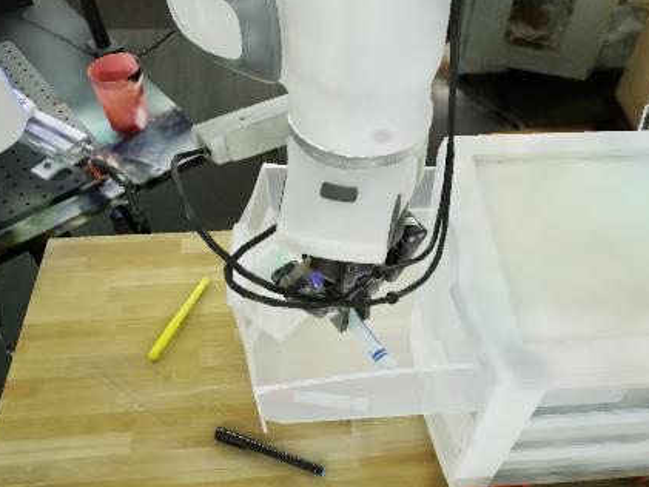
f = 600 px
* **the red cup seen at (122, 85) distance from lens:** 39.0 inches
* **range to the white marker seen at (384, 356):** 19.8 inches
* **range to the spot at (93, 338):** 32.0 inches
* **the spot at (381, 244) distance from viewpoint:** 13.1 inches
